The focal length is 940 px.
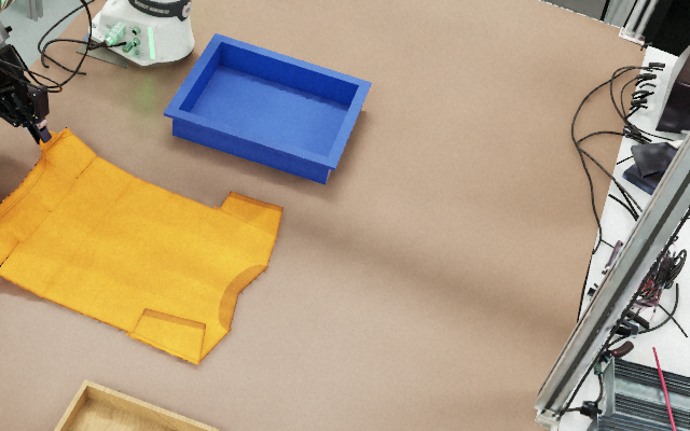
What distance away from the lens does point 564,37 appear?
7.642 feet

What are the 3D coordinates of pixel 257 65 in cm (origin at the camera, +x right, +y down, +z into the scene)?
(-18.7, -32.0, 200.8)

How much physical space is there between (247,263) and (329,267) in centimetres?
15.0

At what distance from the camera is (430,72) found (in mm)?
2148

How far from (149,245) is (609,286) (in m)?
0.801

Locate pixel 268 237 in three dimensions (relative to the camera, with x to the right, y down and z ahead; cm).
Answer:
(-14.0, 4.1, 173.7)

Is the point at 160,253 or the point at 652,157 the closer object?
the point at 160,253

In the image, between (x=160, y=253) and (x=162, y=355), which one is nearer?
(x=162, y=355)

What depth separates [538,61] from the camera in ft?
7.361

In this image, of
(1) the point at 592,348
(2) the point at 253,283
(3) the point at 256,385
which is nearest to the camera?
(1) the point at 592,348

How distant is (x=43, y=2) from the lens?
3226 mm

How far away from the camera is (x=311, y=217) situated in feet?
5.889

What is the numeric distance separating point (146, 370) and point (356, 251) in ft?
1.491

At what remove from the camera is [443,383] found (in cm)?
159.6

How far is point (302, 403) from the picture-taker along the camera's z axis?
1.524m

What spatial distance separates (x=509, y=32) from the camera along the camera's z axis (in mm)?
2302

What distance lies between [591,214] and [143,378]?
3.155 feet
